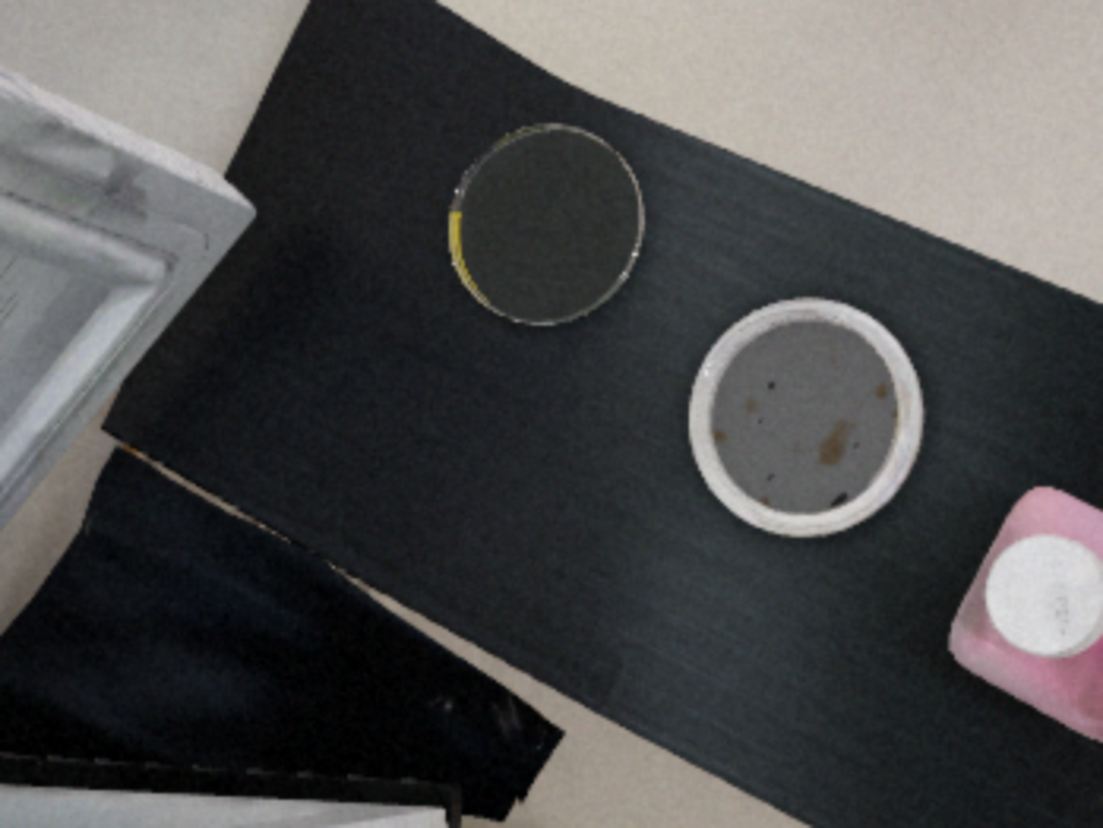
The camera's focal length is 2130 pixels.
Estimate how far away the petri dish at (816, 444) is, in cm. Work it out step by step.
Actual size ~ 10.3 cm
Opposite edges: (805, 297), (805, 536)
Apparent size = 536 - 297 = 239 px
Depth = focal length * actual size / apparent size = 2130 * 10.3 / 239 = 91.8 cm
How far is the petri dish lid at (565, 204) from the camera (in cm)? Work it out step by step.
Actual size ~ 9.1 cm
Opposite edges: (474, 296), (615, 155)
Apparent size = sqrt((615 - 474)**2 + (296 - 155)**2) = 199 px
Depth = focal length * actual size / apparent size = 2130 * 9.1 / 199 = 97.4 cm
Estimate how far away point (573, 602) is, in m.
0.933
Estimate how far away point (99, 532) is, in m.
0.991
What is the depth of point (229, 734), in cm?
96.3
